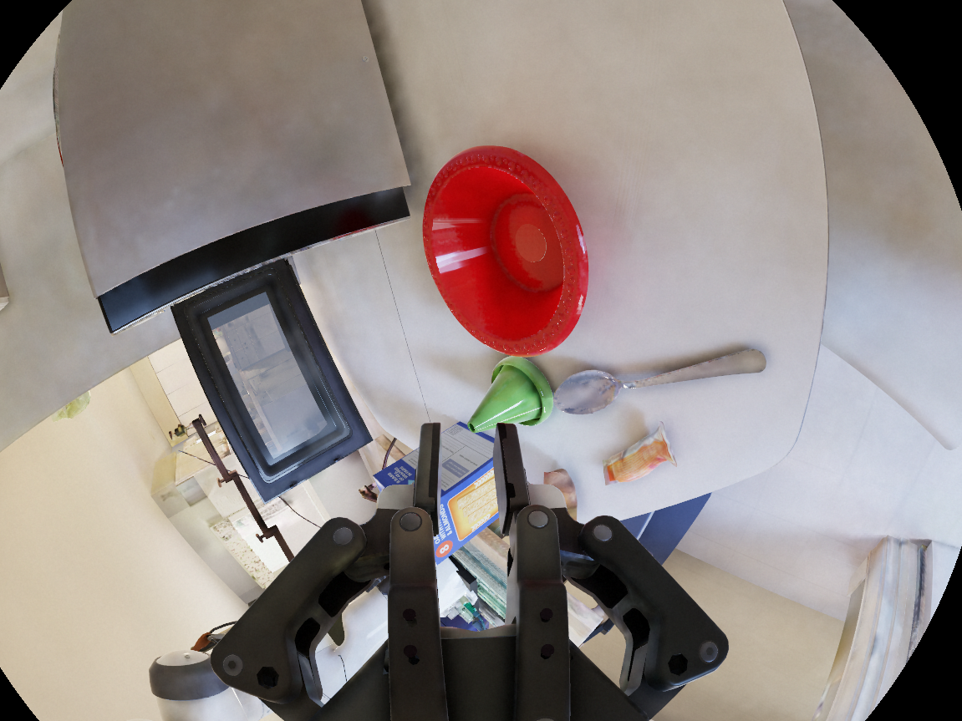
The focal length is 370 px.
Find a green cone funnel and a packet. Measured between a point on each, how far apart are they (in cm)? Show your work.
Green cone funnel: at (524, 401), depth ≈ 31.7 cm
Packet: at (635, 458), depth ≈ 26.1 cm
Difference across the image ≈ 9.1 cm
Depth difference = 31.7 - 26.1 = 5.6 cm
Straight-line distance = √(difference across the image² + depth difference²) = √(9.1² + 5.6²) = 10.7 cm
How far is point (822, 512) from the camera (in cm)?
62.3
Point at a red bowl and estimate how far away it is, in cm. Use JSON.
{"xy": [487, 233], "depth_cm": 28.7}
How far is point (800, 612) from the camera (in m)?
0.715
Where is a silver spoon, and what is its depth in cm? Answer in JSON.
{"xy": [592, 394], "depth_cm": 27.5}
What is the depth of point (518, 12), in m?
0.160
